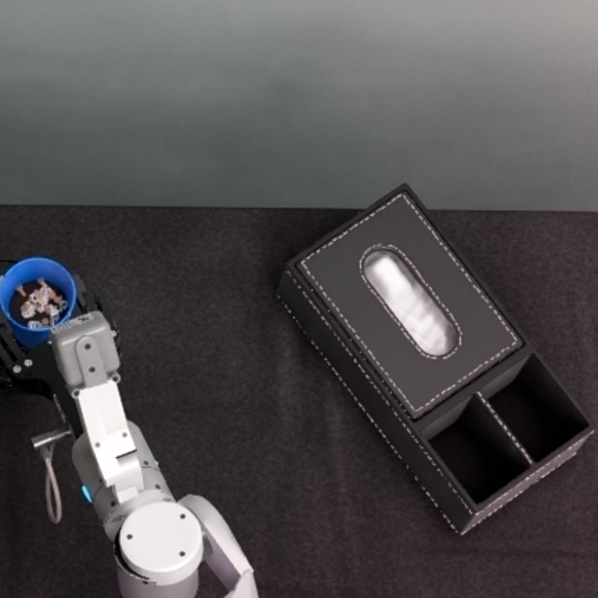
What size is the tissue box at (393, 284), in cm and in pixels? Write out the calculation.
Real size ≈ 16.4 cm
Endpoints: (349, 227), (467, 381)
Apparent size = √((467 − 349)² + (381 − 227)²) = 194 px
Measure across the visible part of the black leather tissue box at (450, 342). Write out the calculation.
Real size ≈ 15.0 cm
Endpoints: (362, 409), (501, 304)
Apparent size = √((501 − 362)² + (409 − 304)²) = 174 px
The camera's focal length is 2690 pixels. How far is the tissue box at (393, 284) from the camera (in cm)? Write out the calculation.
Depth = focal length × real size ÷ apparent size = 2690 × 16.4 ÷ 194 = 227.4 cm
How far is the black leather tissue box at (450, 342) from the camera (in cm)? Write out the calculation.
Depth = focal length × real size ÷ apparent size = 2690 × 15.0 ÷ 174 = 231.9 cm
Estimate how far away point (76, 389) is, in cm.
195.6
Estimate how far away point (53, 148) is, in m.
2.979
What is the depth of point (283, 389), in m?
2.320
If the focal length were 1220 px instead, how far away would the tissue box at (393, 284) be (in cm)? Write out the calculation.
Depth = focal length × real size ÷ apparent size = 1220 × 16.4 ÷ 194 = 103.1 cm
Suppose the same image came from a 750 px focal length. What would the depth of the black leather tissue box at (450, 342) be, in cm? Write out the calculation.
Depth = focal length × real size ÷ apparent size = 750 × 15.0 ÷ 174 = 64.7 cm
